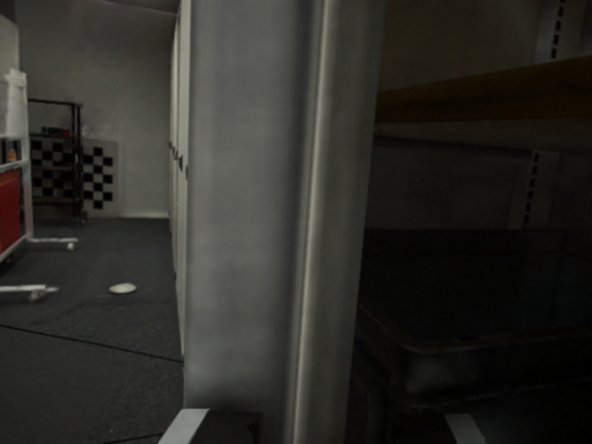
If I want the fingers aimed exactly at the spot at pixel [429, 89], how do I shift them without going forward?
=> 5.9 centimetres to the right and 10.7 centimetres up
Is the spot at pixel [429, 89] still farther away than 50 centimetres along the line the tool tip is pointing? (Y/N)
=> N
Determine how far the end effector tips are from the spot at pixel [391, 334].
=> About 24.4 centimetres
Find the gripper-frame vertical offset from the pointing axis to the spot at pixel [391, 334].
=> 6.1 centimetres down
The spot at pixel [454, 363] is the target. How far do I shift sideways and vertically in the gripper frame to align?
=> 9.0 centimetres to the right and 8.4 centimetres down
